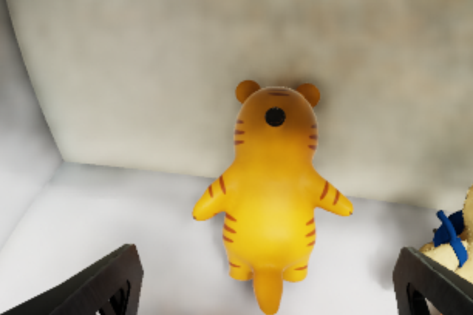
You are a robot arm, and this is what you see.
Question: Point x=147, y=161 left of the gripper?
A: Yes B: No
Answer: A

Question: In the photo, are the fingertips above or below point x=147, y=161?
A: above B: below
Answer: B

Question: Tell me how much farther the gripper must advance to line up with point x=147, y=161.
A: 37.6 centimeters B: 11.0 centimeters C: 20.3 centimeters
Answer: C

